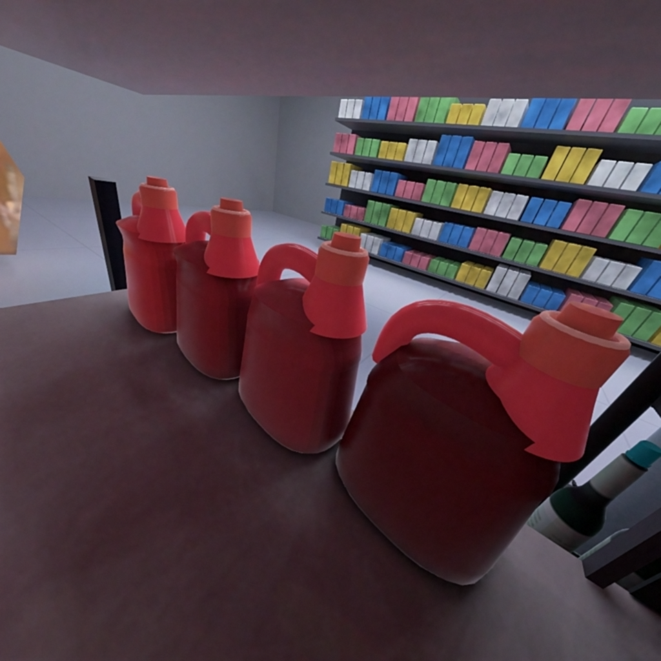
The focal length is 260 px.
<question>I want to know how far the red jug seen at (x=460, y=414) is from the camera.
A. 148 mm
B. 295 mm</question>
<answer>A</answer>
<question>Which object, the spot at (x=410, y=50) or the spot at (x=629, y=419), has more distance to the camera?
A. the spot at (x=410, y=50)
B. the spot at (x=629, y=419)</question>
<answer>B</answer>
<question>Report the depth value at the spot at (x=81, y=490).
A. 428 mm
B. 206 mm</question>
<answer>B</answer>
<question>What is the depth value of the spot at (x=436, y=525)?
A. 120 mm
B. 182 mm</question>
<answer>B</answer>
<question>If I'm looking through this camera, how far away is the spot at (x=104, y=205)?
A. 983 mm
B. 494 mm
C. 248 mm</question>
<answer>B</answer>
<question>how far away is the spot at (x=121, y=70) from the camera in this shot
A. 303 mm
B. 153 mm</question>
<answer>A</answer>
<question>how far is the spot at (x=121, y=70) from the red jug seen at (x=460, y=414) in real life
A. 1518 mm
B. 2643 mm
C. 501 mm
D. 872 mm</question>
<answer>C</answer>
